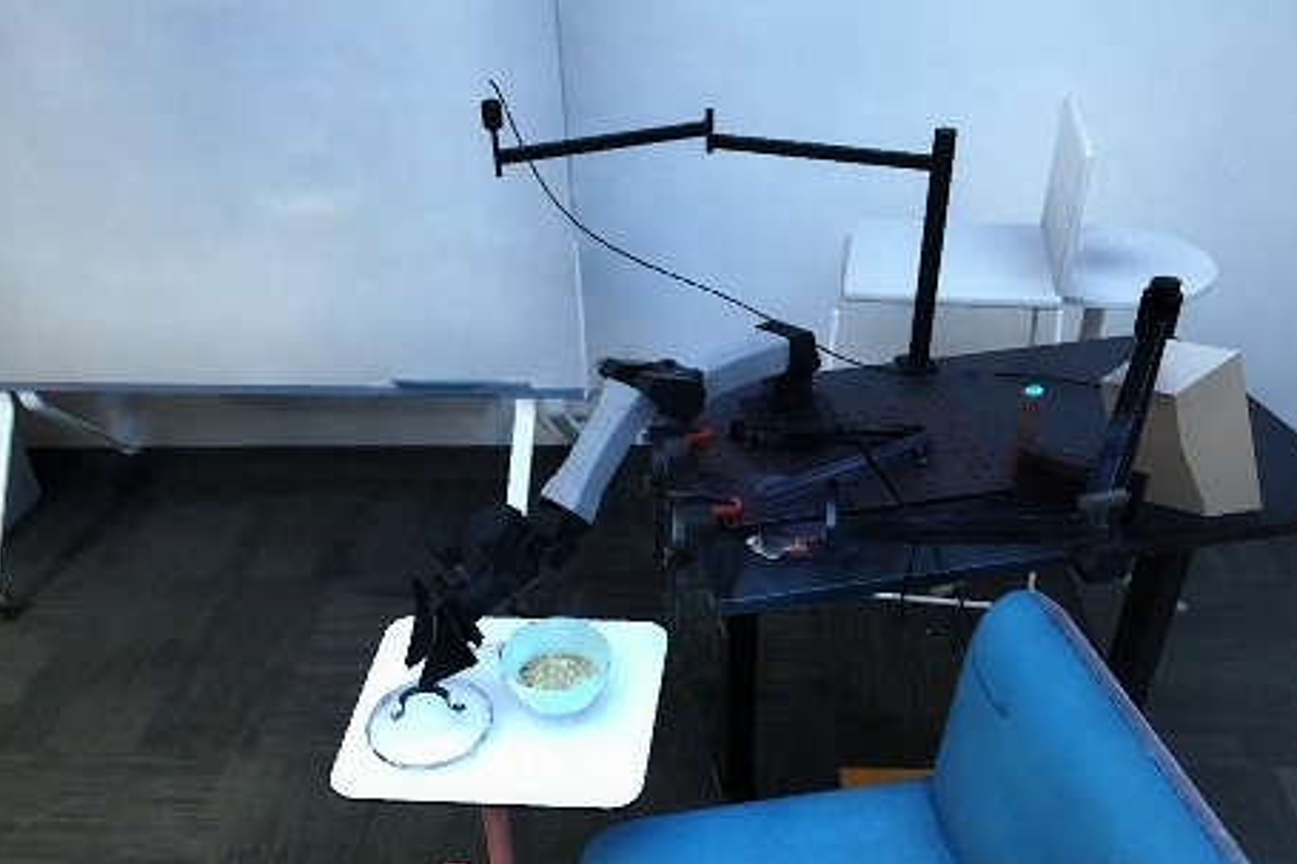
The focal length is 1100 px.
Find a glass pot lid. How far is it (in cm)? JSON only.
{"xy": [400, 728], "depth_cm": 143.0}
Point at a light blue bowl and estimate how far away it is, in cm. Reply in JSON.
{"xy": [562, 637], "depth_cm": 152.9}
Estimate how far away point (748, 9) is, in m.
2.519
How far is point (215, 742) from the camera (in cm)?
233.3
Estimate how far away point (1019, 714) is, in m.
1.297
